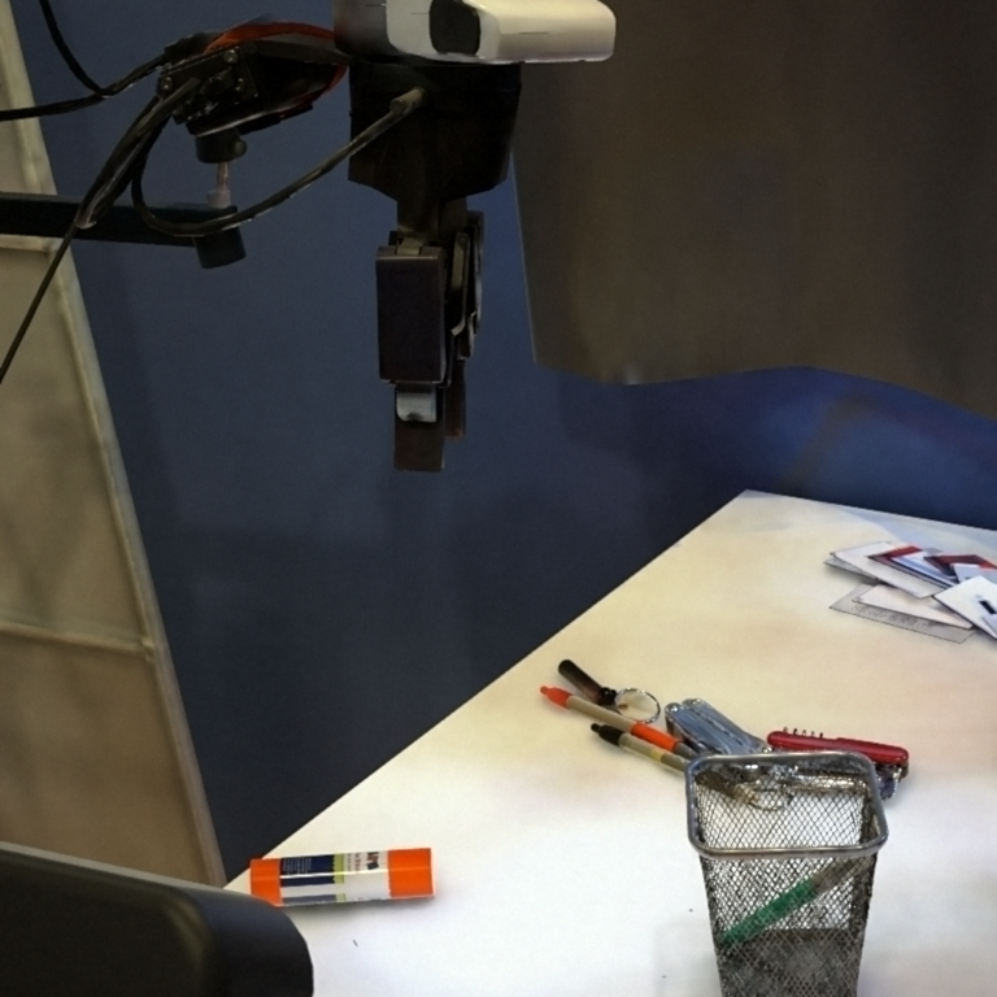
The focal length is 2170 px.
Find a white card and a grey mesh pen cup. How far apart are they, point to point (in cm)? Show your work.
White card: pixel (965, 595), depth ≈ 154.4 cm
Grey mesh pen cup: pixel (766, 976), depth ≈ 110.0 cm
Difference in the image plane ≈ 26.2 cm
Depth difference = 154.4 − 110.0 = 44.4 cm
Straight-line distance = √(difference in the image plane² + depth difference²) = √(26.2² + 44.4²) = 51.6 cm
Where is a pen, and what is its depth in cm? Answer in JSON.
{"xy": [675, 763], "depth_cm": 135.3}
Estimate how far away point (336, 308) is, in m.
1.956
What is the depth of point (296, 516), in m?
2.073
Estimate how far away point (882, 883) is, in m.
1.229
